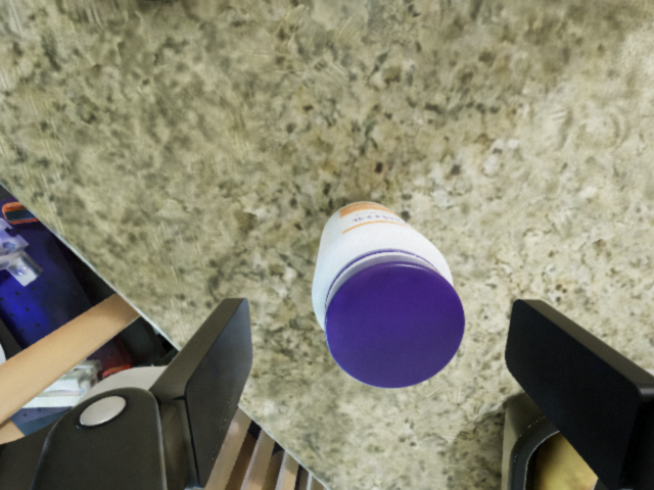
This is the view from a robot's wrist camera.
Out of the spot at column 48, row 414 and the spot at column 271, row 424, which is closer in?
the spot at column 271, row 424
Depth of the spot at column 302, row 203 from the viewer?
approximately 180 mm
Depth-wise, the spot at column 503, row 362 or the spot at column 87, row 6: which comes first?
the spot at column 87, row 6
